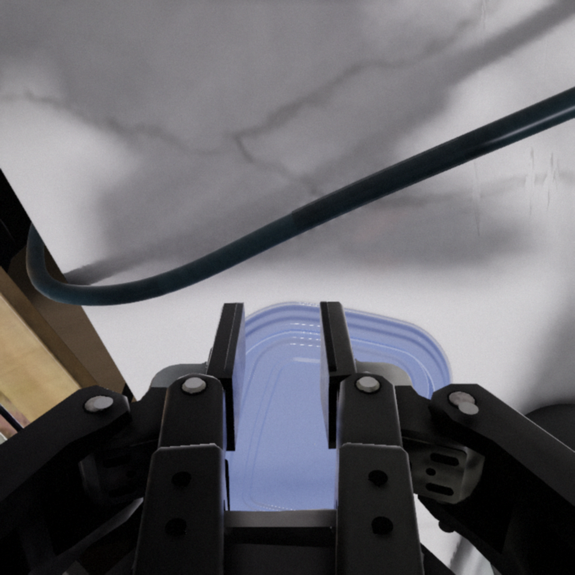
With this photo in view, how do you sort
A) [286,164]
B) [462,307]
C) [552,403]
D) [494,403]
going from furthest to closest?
1. [552,403]
2. [462,307]
3. [286,164]
4. [494,403]

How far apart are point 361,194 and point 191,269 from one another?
70 mm

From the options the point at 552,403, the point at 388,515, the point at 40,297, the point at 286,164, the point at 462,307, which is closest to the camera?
the point at 388,515

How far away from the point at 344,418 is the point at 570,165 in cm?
16.9

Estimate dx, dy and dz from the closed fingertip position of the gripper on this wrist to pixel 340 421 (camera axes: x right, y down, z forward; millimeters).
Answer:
(11, 13, -54)

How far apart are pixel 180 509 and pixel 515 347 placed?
21.6 centimetres

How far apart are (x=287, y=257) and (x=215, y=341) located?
4.23 inches

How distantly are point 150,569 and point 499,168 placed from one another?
0.198 meters

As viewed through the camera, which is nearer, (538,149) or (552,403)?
(538,149)

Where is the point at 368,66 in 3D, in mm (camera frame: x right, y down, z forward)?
(30, -81, 202)

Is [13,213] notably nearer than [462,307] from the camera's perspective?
No

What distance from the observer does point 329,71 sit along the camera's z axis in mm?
203

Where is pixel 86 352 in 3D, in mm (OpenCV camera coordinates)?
(-503, 162, 1371)

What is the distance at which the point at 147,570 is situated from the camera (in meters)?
0.072

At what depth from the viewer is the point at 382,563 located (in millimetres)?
73

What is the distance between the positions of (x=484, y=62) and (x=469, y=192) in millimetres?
49

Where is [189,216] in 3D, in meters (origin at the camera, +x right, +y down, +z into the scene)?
(-0.041, -0.030, 0.230)

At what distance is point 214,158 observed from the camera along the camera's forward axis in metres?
0.218

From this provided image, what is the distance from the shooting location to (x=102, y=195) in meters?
0.226

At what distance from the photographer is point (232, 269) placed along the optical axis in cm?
24.1

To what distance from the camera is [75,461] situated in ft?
0.330

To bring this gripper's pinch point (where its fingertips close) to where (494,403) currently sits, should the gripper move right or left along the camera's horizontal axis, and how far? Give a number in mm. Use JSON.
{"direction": "right", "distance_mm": 42}

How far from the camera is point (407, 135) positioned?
21.3 centimetres

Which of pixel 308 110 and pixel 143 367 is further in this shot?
pixel 143 367

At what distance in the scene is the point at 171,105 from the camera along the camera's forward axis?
0.686ft

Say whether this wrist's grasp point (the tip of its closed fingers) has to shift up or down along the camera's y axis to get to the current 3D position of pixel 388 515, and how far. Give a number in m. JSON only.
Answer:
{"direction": "down", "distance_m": 0.020}

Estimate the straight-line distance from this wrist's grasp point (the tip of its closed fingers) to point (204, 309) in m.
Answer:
0.098
